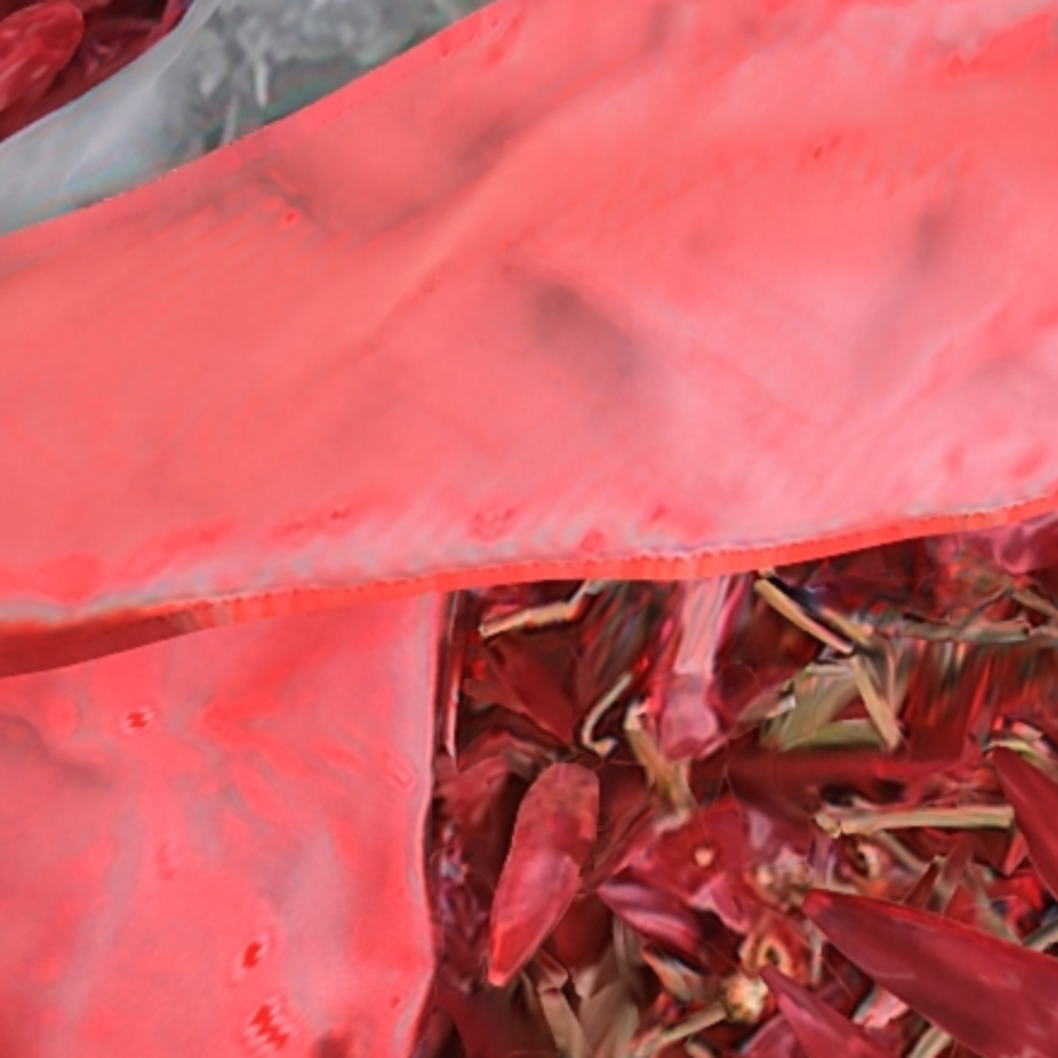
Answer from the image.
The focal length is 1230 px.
What's the minimum gripper opening that fits around the pinkish red chili @ <518, 933>?
0.017 metres

Figure out the length of the pinkish red chili @ <518, 933>.
0.049 metres

Please report the distance between the lens and the pinkish red chili @ <518, 933>.
0.276 metres

